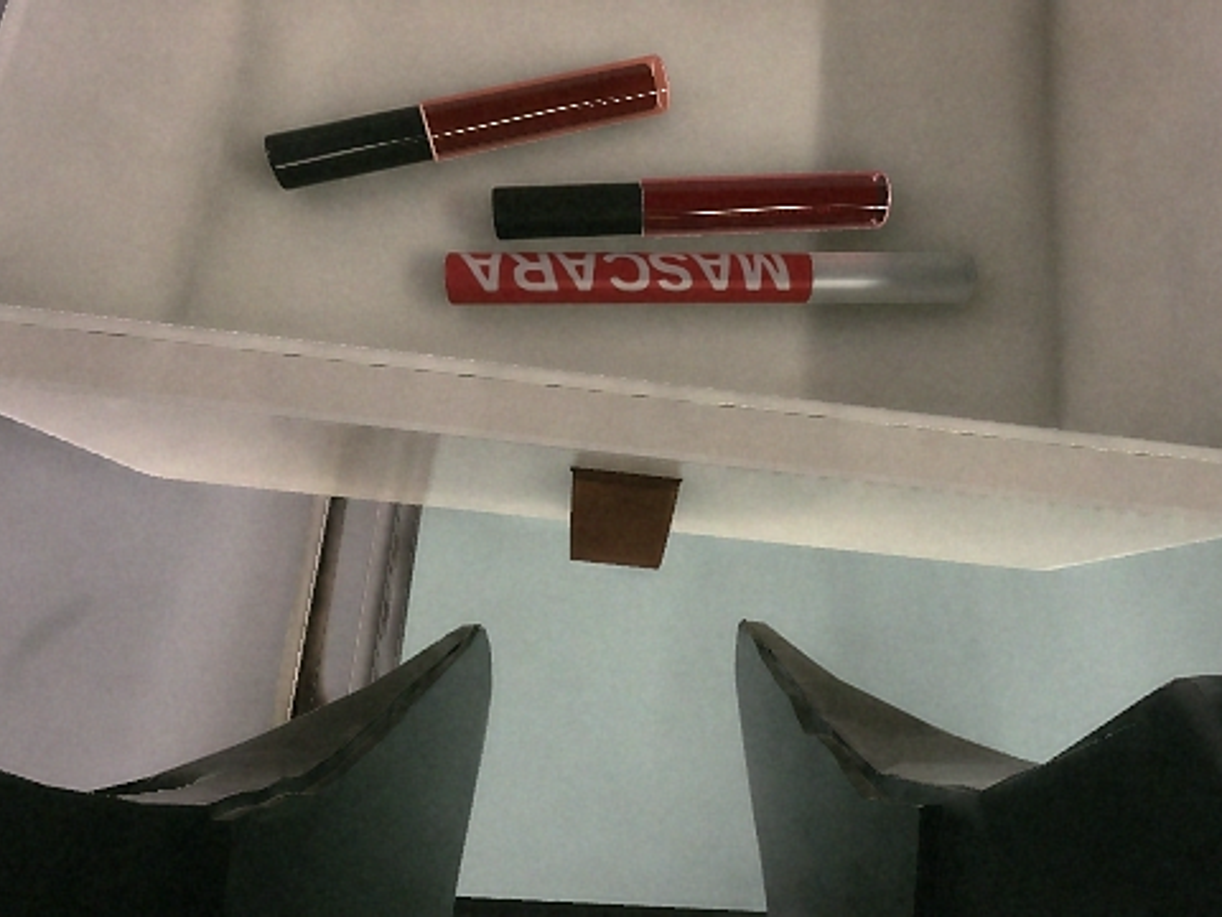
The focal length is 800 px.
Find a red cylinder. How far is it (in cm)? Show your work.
Position in the image: (721, 273)
Opposite edges: (445, 278), (811, 278)
Size in pixels = 811 - 445 = 366 px
Real size ≈ 9.1 cm
Depth = focal length × real size / size in pixels = 800 × 9.1 / 366 = 19.9 cm
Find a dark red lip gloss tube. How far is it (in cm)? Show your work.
Position in the image: (528, 115)
Opposite edges: (425, 132), (669, 83)
Size in pixels = √((669 - 425)² + (132 - 83)²) = 249 px
Real size ≈ 6.5 cm
Depth = focal length × real size / size in pixels = 800 × 6.5 / 249 = 20.9 cm
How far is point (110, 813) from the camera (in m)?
0.046
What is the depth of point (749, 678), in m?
0.127
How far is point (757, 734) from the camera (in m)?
0.122
